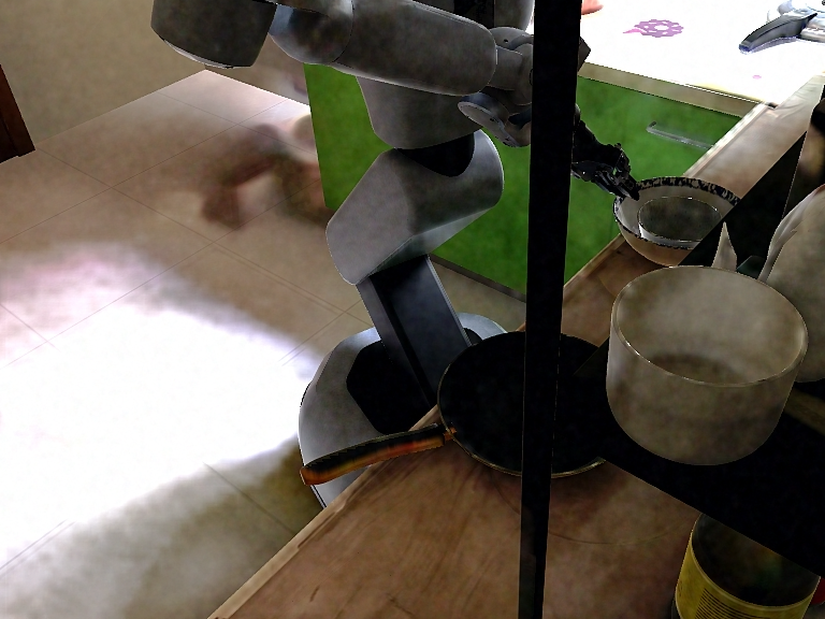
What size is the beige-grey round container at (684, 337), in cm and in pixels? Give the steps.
Physical size ≈ 12.2 cm
Edges: (666, 458), (729, 269)
Size in the image = √((729 - 666)² + (458 - 269)²) = 199 px
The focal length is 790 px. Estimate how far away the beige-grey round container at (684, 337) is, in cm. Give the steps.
Distance = focal length × physical size / size in the image = 790 × 12.2 / 199 = 48.4 cm
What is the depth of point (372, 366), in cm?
166.6
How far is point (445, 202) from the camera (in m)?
1.196
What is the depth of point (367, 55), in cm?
70.9
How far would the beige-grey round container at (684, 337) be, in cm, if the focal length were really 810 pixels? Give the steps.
Distance = focal length × physical size / size in the image = 810 × 12.2 / 199 = 49.7 cm
